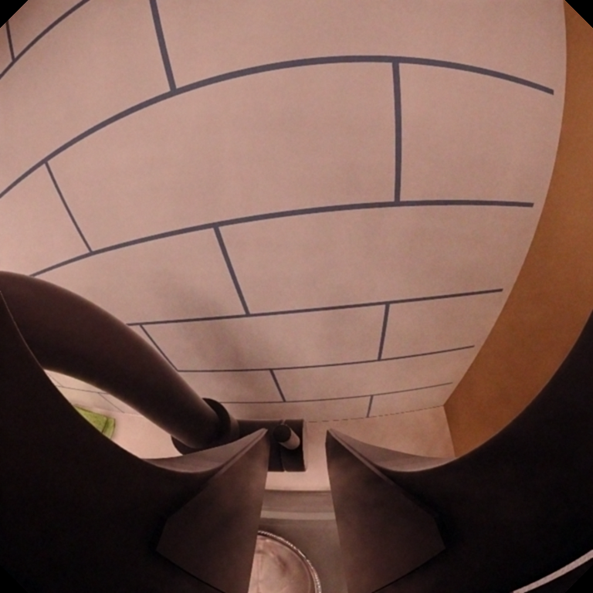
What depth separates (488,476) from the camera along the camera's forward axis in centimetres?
1.6

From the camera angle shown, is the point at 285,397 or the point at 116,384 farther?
the point at 285,397

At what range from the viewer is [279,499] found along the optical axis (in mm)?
132

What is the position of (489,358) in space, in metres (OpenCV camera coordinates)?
(0.091, 0.029, 0.106)

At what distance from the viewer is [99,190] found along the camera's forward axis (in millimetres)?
62

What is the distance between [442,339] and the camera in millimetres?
108

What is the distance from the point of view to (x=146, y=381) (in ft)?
0.231

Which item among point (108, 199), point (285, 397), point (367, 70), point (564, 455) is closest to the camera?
point (564, 455)

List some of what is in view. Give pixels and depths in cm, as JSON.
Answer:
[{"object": "tap spout", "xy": [137, 382], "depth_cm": 6.8}]

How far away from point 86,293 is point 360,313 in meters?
0.110

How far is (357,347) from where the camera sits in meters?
0.111

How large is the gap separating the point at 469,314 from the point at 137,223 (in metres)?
0.124

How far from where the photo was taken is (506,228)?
2.71 inches

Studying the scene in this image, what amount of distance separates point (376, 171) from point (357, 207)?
1.1 cm

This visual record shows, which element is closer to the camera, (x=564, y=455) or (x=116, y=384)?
(x=564, y=455)

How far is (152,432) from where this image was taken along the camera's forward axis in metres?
0.177

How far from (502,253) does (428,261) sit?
3.0 cm

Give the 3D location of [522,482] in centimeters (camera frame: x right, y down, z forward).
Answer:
(1.7, 1.4, 1.2)
